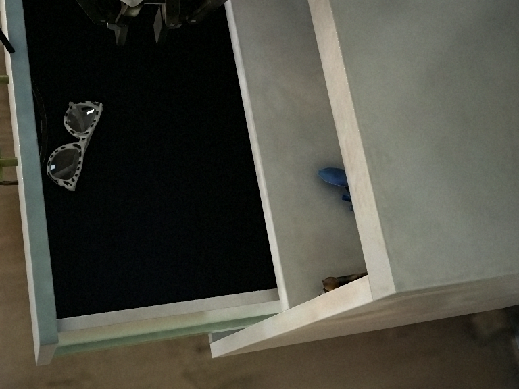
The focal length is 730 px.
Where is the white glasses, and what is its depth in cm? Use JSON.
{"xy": [87, 114], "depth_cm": 92.7}
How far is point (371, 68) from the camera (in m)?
0.518
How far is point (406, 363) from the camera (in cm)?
112.5
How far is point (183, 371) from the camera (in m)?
1.024
